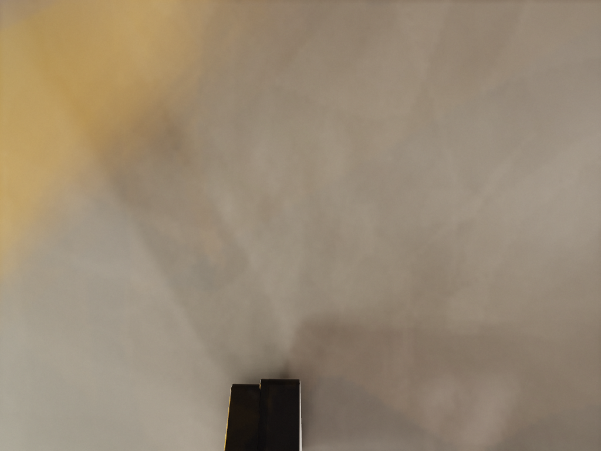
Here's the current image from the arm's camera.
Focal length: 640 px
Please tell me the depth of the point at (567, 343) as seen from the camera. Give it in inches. Around 3.3 in
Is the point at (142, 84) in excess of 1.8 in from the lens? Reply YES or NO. YES
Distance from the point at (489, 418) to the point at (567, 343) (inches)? Around 0.7 in
